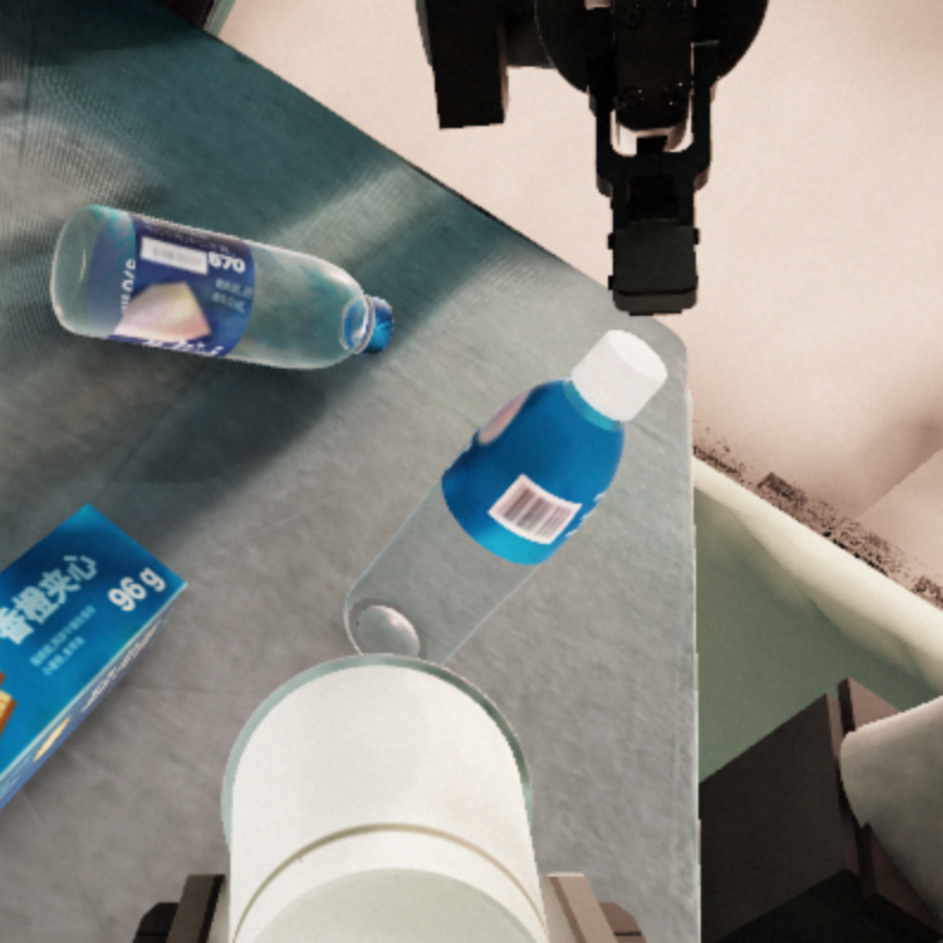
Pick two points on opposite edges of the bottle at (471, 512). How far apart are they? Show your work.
True size ≈ 5.9 cm
Edge pixels: (434, 482), (540, 567)
Size in the image = √((540 - 434)² + (567 - 482)²) = 136 px
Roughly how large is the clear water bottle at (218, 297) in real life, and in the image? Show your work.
True size ≈ 18.6 cm
Edge pixels: (52, 261), (372, 332)
Size in the image = √((372 - 52)² + (332 - 261)²) = 328 px
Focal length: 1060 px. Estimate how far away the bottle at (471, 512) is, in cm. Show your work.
Distance = focal length × true size / size in the image = 1060 × 5.9 / 136 = 46.0 cm
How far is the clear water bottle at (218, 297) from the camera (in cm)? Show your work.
Distance = focal length × true size / size in the image = 1060 × 18.6 / 328 = 60.1 cm
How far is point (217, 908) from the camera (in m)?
0.184
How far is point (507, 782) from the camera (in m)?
0.216
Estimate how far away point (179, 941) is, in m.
0.171
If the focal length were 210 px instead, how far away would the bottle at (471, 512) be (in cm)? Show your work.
Distance = focal length × true size / size in the image = 210 × 5.9 / 136 = 9.1 cm
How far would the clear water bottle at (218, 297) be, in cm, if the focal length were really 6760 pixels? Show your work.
Distance = focal length × true size / size in the image = 6760 × 18.6 / 328 = 383.3 cm
